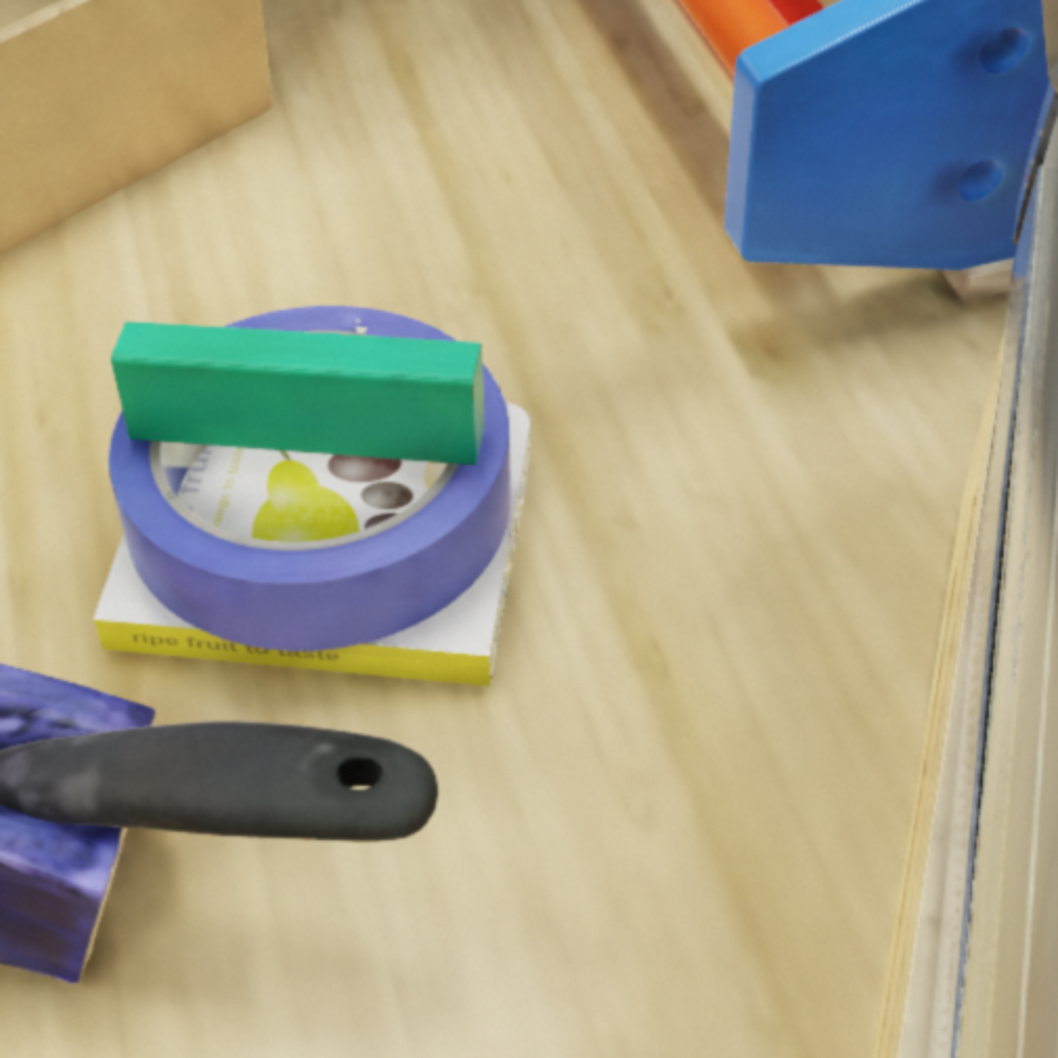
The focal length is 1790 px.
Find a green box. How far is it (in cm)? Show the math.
Pixel: (177, 386)
Endpoints: (115, 381), (483, 404)
Size in pixels = √((483 − 115)² + (404 − 381)²) = 369 px
Actual size ≈ 9.2 cm
Distance from the camera = focal length × actual size / size in pixels = 1790 × 9.2 / 369 = 44.6 cm
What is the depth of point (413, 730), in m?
0.438
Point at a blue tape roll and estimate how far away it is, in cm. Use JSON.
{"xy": [451, 514], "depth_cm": 43.2}
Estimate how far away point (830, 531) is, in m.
0.466
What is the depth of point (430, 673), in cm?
44.5
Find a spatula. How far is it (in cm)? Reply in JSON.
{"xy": [49, 818], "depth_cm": 37.7}
